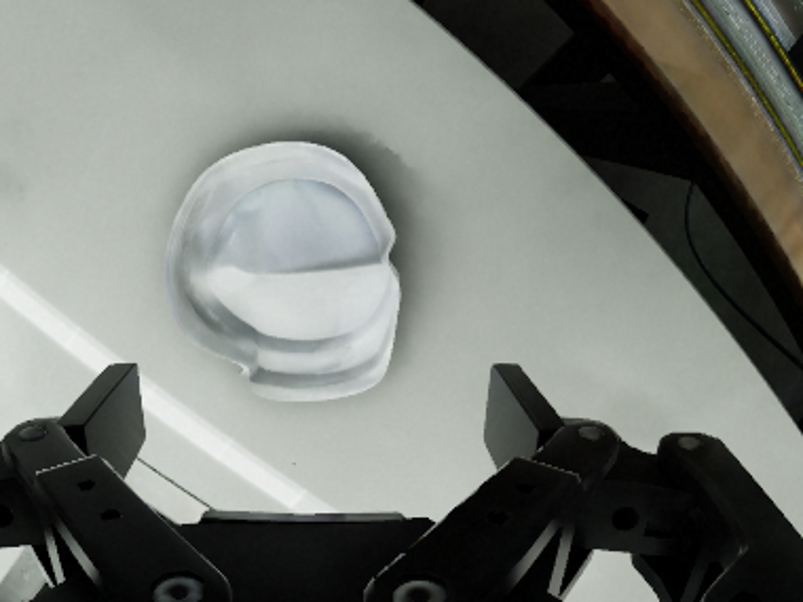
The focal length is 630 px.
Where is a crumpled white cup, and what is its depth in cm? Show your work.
Pixel: (309, 260)
Opposite edges: (282, 142), (282, 400)
Apparent size = 400 − 142 = 258 px
Real size ≈ 9.2 cm
Depth = focal length × real size ÷ apparent size = 630 × 9.2 ÷ 258 = 22.5 cm
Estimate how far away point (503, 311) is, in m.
0.232
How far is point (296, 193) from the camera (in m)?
0.212
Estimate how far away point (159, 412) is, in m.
0.242
